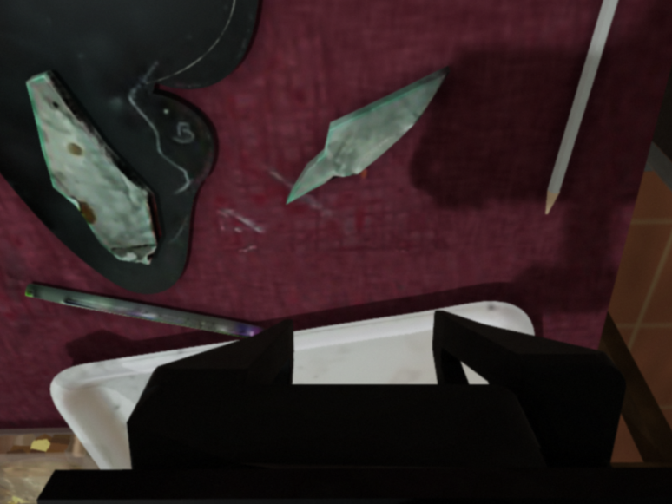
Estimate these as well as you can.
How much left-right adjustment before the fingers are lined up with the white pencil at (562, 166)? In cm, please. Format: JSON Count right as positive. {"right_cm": 9.9}
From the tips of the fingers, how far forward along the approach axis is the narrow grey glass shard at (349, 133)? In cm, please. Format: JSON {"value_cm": 10.1}
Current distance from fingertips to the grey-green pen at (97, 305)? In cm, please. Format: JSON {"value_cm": 20.3}
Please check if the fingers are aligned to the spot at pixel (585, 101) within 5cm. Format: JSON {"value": false}
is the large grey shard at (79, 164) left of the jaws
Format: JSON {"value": true}
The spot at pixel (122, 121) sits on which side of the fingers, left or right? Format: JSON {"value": "left"}
